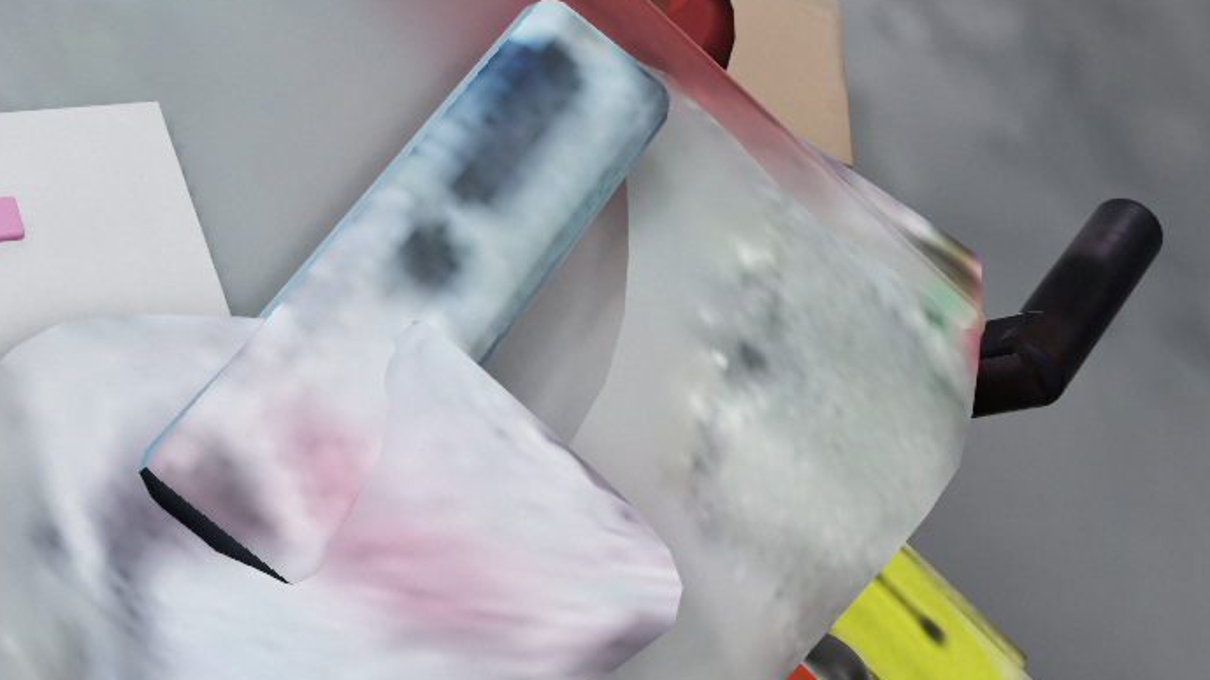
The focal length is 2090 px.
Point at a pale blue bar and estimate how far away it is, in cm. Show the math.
Pixel: (541, 104)
Edges: (332, 230), (490, 358)
Size in pixels = sqrt((490 - 332)^2 + (358 - 230)^2) = 203 px
True size ≈ 2.3 cm
Depth = focal length * true size / size in pixels = 2090 * 2.3 / 203 = 23.7 cm
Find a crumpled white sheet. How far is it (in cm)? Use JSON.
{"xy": [466, 528], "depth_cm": 21.4}
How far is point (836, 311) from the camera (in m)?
0.268
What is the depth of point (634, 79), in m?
0.260
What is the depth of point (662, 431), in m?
0.240
